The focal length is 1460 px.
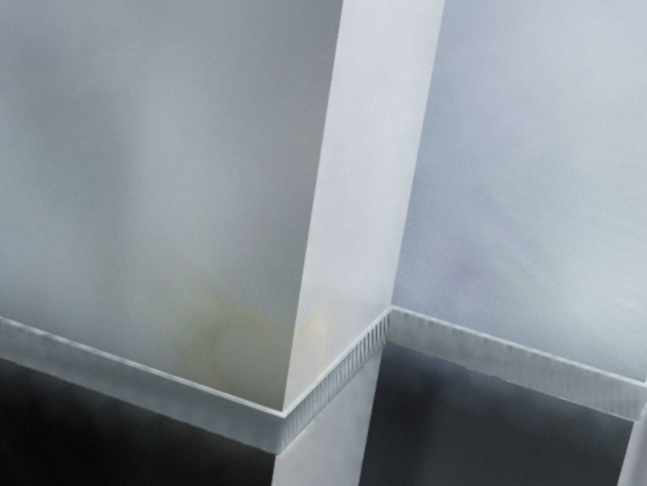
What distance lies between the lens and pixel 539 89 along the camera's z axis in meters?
1.118

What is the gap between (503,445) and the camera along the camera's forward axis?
48.32 inches

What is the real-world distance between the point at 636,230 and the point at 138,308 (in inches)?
15.00

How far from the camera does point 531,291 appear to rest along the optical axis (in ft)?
3.848

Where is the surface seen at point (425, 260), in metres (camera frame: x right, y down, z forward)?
(0.083, 0.014, 1.201)

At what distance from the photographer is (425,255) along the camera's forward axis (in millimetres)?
1199

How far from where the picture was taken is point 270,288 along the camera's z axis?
1.007m

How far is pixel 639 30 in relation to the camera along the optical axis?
3.527 feet

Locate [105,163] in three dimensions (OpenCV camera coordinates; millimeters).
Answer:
(-154, -57, 1026)

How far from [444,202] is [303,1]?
297 mm

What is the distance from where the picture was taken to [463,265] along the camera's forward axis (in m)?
1.189

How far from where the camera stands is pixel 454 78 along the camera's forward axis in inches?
44.93

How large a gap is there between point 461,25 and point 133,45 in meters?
0.273

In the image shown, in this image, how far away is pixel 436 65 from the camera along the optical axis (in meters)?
1.144

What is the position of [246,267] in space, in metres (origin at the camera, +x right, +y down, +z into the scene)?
(-0.054, 0.017, 1.009)

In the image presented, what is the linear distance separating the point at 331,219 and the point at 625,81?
248 mm
